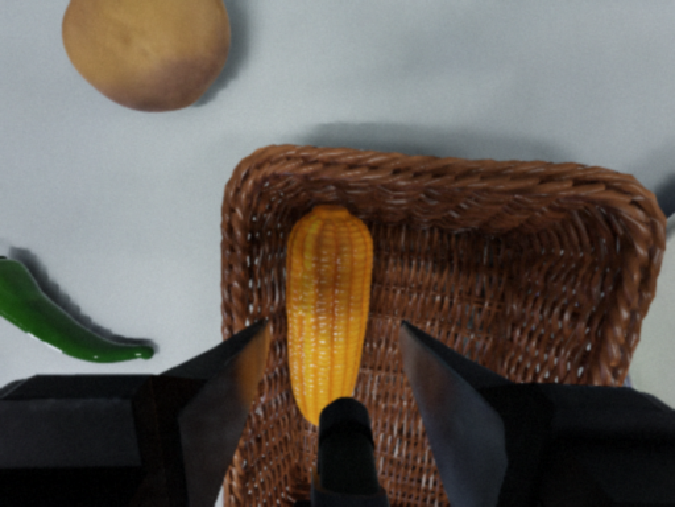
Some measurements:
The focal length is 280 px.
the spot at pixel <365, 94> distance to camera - 17.8cm
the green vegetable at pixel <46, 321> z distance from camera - 23.0cm
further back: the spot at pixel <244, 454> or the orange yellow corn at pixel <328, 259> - the spot at pixel <244, 454>
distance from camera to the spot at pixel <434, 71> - 16.9cm
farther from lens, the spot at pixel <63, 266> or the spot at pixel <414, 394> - the spot at pixel <63, 266>
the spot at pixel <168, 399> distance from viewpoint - 5.8cm
